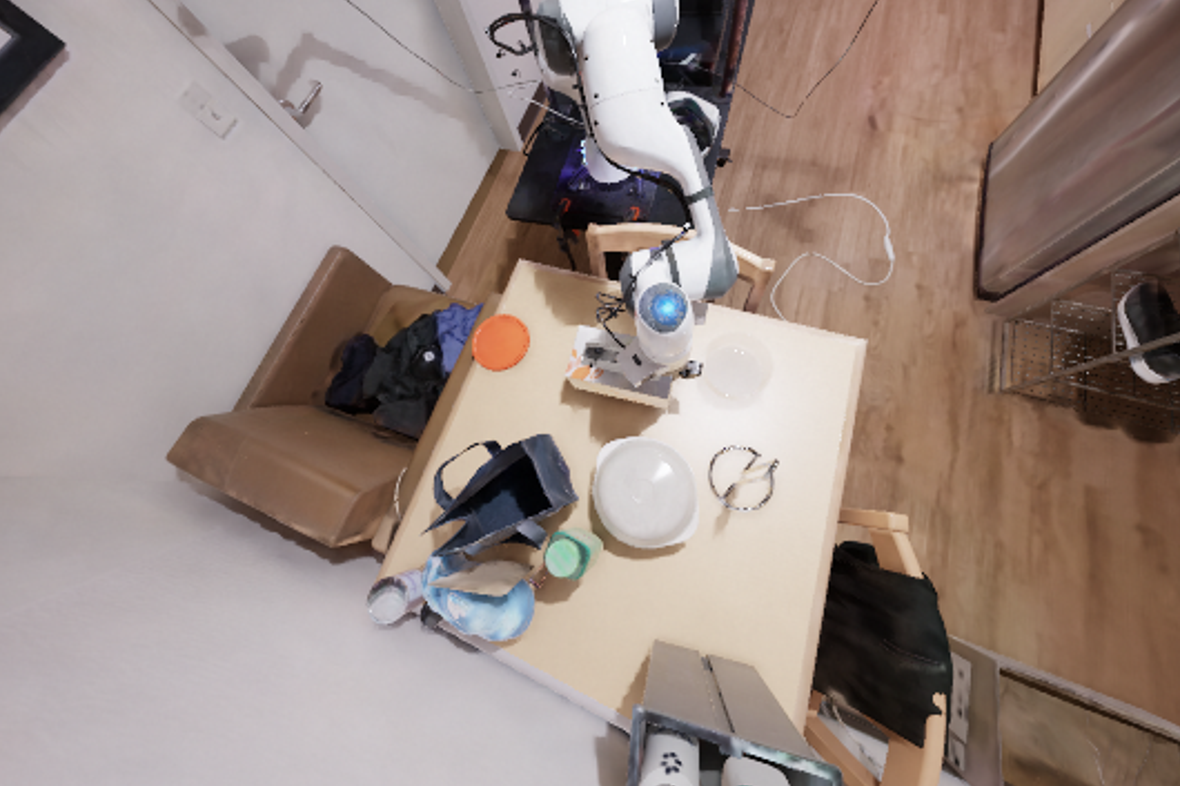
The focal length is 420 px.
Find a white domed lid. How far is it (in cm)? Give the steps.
Position in the image: (646, 502)
Edges: (594, 494), (696, 494)
Apparent size = 696 - 594 = 102 px
Real size ≈ 19.3 cm
Depth = focal length × real size / apparent size = 420 × 19.3 / 102 = 79.5 cm
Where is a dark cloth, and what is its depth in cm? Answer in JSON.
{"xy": [352, 377], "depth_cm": 139.1}
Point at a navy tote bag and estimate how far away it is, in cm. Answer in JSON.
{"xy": [528, 486], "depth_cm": 95.9}
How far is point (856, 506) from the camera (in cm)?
150.2
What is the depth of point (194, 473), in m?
1.048
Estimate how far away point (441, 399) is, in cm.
116.5
